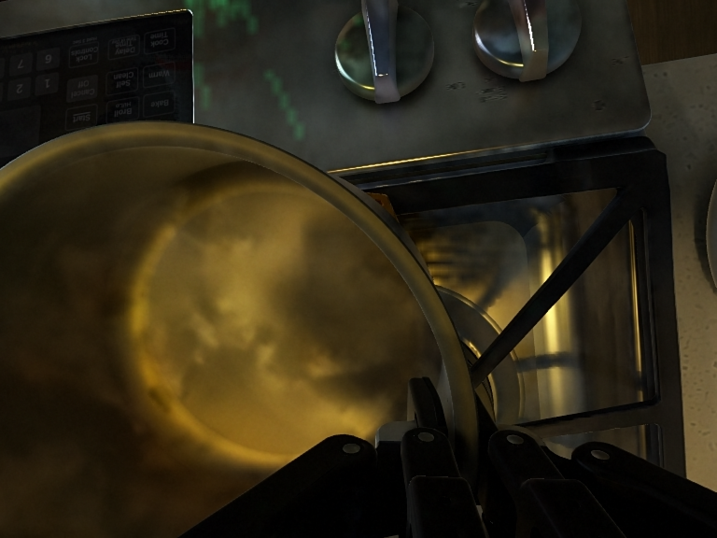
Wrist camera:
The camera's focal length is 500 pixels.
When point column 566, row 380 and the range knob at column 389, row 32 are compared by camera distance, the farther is point column 566, row 380.
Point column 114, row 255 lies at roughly 0.23 meters from the camera.
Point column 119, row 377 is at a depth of 0.24 meters.
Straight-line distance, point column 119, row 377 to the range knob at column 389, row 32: 0.21 meters.
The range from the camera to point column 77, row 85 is 0.30 meters.
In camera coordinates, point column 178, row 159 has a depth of 0.17 meters.
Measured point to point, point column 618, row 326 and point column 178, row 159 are 0.25 meters apart.
